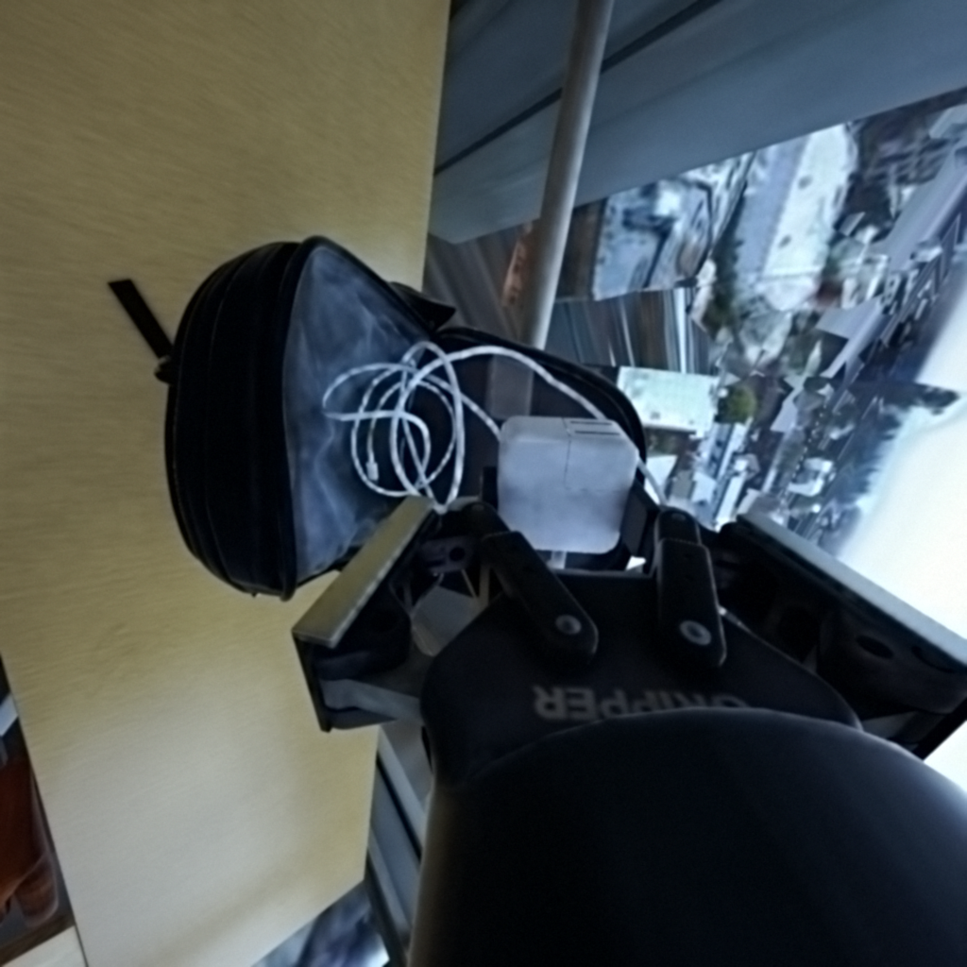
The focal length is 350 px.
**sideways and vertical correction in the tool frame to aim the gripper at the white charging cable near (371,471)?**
Left: 15.2 cm, then down: 7.2 cm

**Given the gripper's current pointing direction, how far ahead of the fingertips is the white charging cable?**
16.6 cm

